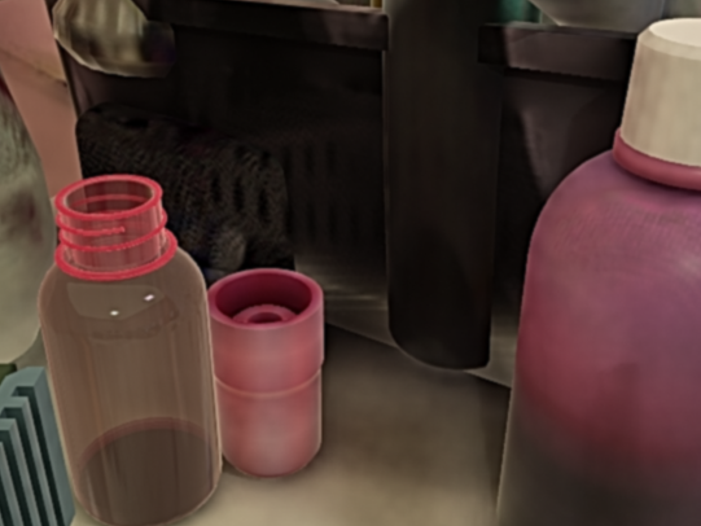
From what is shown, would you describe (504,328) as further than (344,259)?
No

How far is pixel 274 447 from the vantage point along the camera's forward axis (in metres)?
0.240

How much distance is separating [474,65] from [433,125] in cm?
2.1

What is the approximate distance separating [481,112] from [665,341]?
0.099 m

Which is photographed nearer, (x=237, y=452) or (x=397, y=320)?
(x=237, y=452)

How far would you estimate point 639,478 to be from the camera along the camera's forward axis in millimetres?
180

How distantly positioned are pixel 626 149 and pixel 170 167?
0.624ft

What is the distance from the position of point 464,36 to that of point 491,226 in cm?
6.0

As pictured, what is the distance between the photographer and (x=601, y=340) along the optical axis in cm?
17.0

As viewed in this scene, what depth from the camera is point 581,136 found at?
0.232 metres

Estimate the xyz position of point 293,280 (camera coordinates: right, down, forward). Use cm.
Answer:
(-1.7, 0.5, 24.4)

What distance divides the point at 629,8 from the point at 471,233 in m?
0.078

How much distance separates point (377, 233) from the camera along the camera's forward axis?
28.8 centimetres

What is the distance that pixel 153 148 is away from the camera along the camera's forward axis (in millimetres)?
314

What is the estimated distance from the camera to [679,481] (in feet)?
0.586

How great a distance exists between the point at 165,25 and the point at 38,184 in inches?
2.86

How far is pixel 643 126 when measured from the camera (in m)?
0.167

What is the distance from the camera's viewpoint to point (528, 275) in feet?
0.628

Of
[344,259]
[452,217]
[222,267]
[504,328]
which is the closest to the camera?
[452,217]

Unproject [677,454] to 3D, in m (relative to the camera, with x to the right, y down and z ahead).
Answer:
(0.068, 0.040, 0.175)

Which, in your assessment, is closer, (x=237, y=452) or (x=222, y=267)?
(x=237, y=452)

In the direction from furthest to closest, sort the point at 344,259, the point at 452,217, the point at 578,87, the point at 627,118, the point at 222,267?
the point at 222,267 > the point at 344,259 > the point at 452,217 > the point at 578,87 > the point at 627,118

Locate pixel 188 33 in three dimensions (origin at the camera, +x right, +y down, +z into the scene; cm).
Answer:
(-5.6, -8.0, 29.4)
